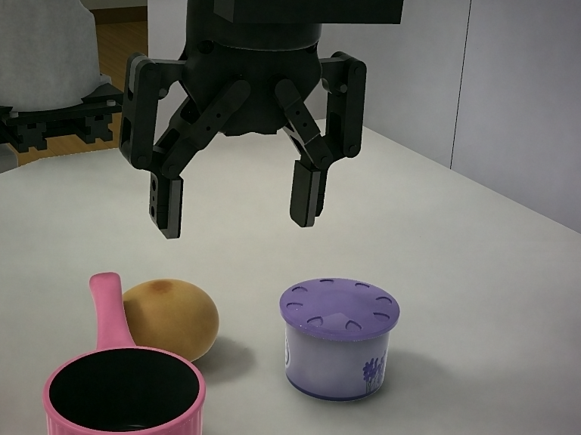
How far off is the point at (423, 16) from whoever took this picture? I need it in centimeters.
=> ~100.6 cm
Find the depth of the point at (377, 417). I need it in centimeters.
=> ~59.3 cm
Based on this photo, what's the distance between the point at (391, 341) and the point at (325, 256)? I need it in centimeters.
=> ~14.1 cm
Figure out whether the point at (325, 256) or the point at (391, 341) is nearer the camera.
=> the point at (391, 341)
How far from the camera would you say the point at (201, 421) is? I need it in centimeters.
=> ~51.2 cm
